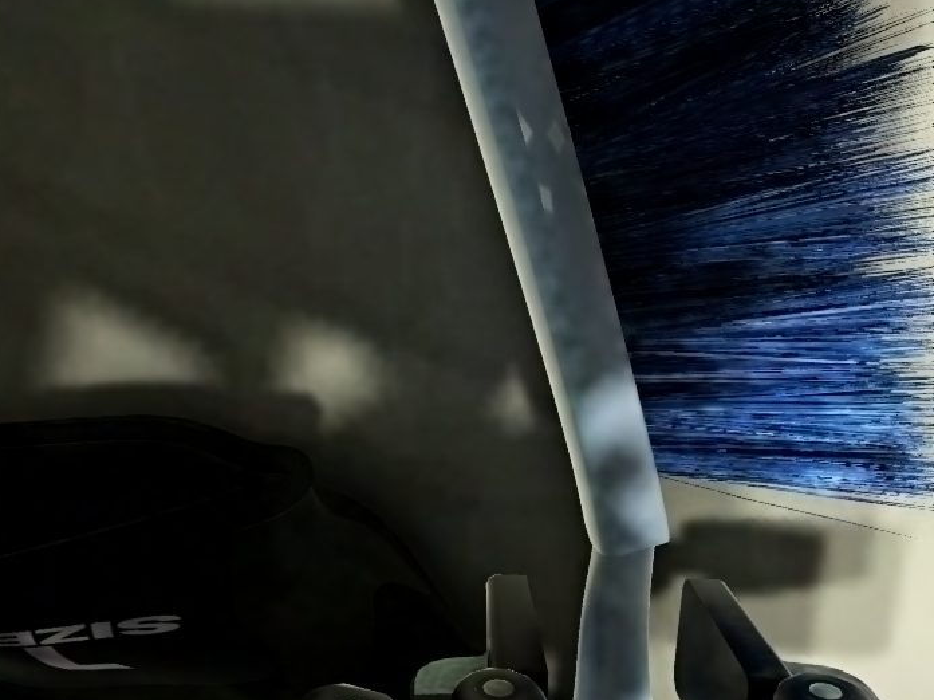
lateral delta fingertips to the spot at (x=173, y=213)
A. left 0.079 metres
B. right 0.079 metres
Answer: A
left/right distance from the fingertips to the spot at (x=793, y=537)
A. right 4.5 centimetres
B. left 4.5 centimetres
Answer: A
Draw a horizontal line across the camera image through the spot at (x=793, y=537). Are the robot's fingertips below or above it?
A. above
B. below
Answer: B
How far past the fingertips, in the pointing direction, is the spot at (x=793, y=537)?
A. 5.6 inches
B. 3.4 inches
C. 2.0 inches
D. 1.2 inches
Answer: D
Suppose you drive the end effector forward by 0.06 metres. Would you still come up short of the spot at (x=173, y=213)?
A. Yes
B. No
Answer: B
